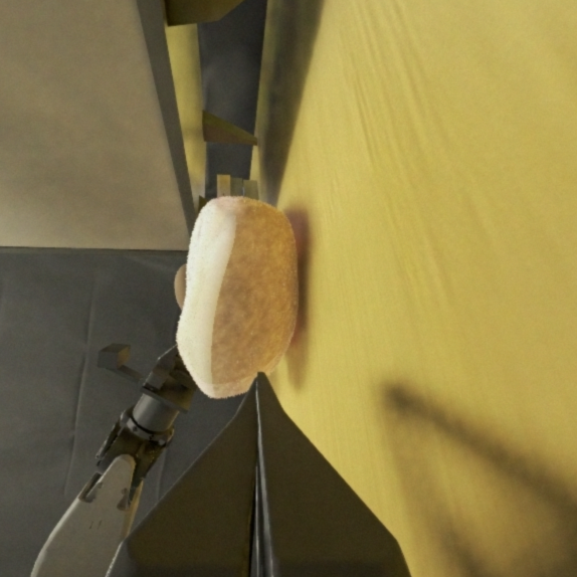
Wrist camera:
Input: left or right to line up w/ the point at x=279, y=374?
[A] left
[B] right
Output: B
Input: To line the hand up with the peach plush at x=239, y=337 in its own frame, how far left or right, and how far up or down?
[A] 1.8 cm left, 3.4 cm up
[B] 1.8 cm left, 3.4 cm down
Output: B
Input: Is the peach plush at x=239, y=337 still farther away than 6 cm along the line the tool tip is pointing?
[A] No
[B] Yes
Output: B
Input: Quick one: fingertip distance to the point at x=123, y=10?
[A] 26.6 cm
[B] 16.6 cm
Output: A
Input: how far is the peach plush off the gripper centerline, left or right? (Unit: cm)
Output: 1.8 cm left
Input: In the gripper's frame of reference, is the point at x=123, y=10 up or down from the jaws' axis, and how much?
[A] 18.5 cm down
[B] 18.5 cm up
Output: B
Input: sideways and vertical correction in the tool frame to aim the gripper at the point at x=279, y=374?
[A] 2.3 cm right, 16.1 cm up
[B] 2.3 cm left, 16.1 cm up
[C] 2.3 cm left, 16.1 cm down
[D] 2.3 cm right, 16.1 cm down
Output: D
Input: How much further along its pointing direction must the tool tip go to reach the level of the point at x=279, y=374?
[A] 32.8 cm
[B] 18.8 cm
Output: B
